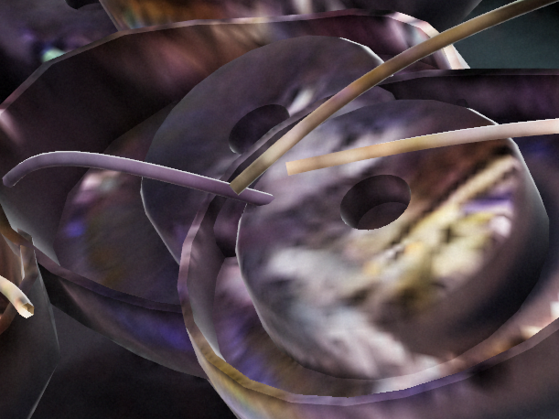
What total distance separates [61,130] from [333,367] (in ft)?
0.30

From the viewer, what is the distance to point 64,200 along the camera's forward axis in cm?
47.0

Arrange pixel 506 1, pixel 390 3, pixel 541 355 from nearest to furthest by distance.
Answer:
pixel 541 355 < pixel 390 3 < pixel 506 1

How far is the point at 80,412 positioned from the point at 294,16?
0.268 ft

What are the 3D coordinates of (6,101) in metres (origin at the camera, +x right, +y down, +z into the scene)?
(-0.046, -0.018, 0.463)

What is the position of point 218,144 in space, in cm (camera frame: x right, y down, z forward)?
(-1.0, -1.0, 43.7)

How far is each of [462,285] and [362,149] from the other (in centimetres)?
2.4

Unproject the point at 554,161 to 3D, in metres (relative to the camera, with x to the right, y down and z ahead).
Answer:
(0.042, -0.007, 0.414)

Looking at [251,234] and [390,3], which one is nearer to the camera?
[251,234]

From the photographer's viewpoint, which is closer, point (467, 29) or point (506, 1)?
point (467, 29)

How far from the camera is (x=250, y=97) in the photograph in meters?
0.44

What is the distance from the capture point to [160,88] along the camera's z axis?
0.47 meters

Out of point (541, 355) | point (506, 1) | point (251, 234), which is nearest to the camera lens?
point (541, 355)

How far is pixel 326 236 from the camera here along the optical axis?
1.310ft

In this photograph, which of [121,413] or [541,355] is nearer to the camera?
[541,355]

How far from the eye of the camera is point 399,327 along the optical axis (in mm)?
388

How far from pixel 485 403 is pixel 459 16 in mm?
111

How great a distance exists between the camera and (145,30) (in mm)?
468

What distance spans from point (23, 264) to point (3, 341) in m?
0.02

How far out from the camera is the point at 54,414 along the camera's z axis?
48.5 centimetres

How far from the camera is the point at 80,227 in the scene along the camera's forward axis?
463mm

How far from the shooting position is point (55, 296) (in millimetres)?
446

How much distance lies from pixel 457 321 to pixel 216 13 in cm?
10.0
